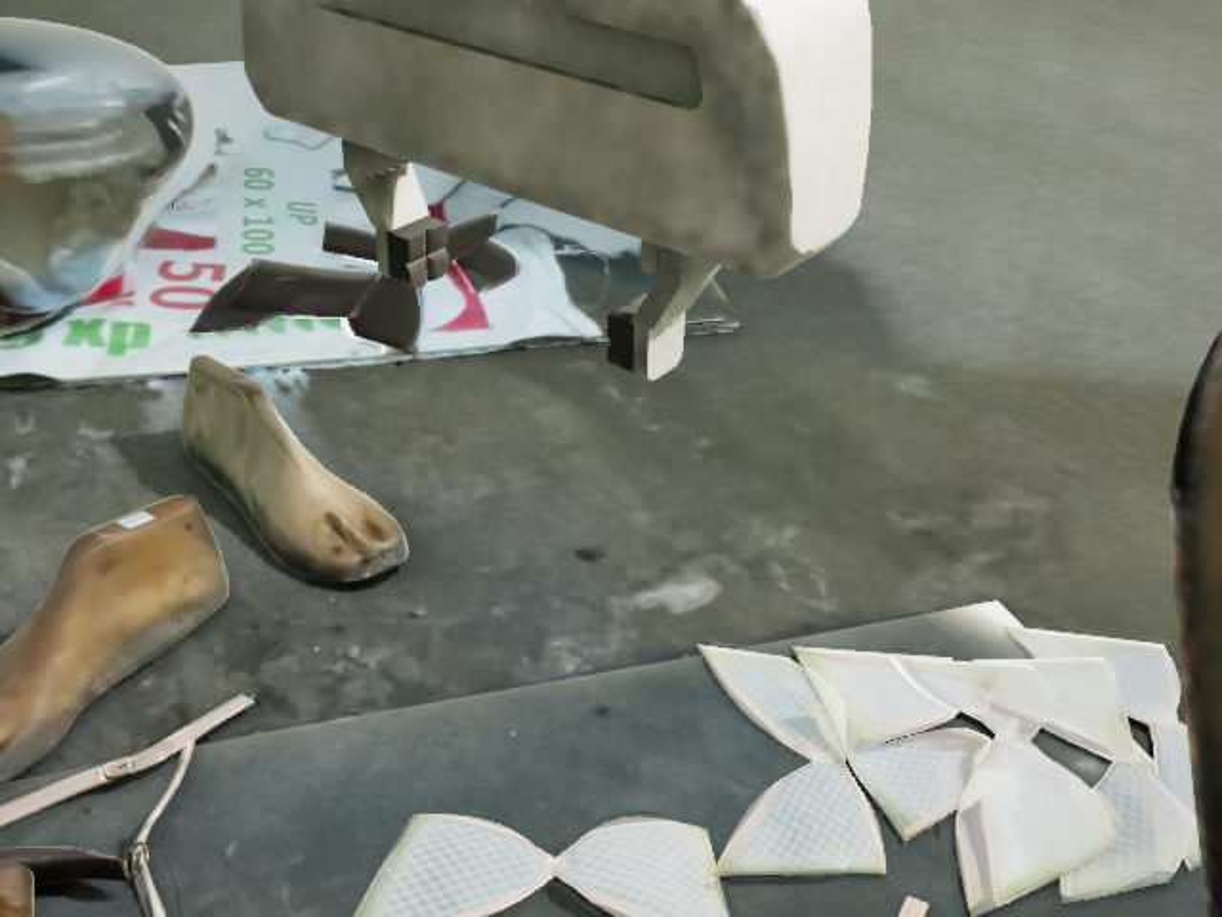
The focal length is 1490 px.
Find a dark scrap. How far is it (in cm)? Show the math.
Location: (302, 295)
Endpoints: (240, 283), (366, 297)
Apparent size = sqrt((366 - 240)**2 + (297 - 283)**2) = 127 px
True size ~ 12.5 cm
Depth = focal length * true size / apparent size = 1490 * 12.5 / 127 = 146.7 cm
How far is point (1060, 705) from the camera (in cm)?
97.9
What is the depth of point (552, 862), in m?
0.855
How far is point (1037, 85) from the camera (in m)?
2.065
